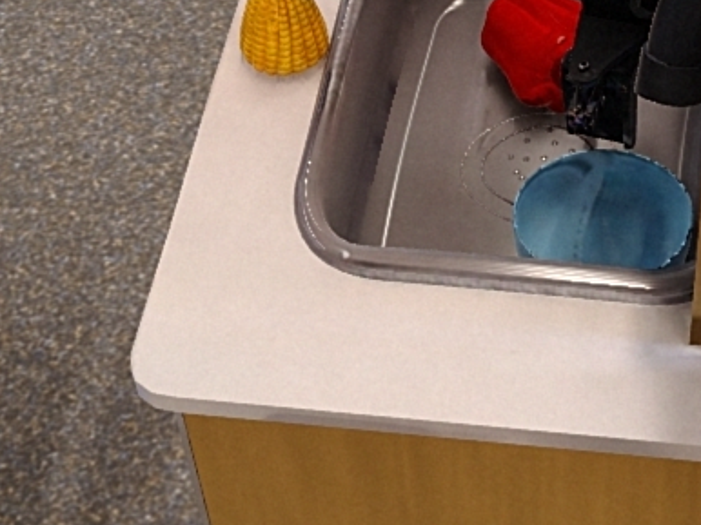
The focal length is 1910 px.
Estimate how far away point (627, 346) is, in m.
0.738
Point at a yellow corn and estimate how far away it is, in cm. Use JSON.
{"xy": [271, 13], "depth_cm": 82.4}
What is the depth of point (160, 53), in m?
1.673
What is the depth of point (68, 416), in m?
1.421
